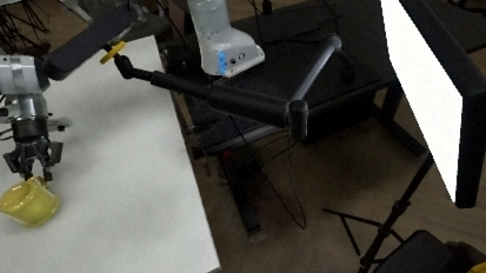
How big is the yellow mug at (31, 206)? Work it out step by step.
Actual size ≈ 11.9 cm
Opposite edges: (14, 185), (44, 222)
Size in pixels = √((44 - 14)² + (222 - 185)²) = 48 px
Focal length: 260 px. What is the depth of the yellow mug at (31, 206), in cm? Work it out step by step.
Depth = focal length × actual size / size in pixels = 260 × 11.9 / 48 = 64.5 cm
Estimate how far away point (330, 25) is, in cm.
112.0
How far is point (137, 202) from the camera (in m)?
0.69
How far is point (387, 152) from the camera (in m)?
1.59
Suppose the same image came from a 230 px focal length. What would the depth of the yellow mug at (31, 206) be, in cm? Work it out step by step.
Depth = focal length × actual size / size in pixels = 230 × 11.9 / 48 = 57.0 cm
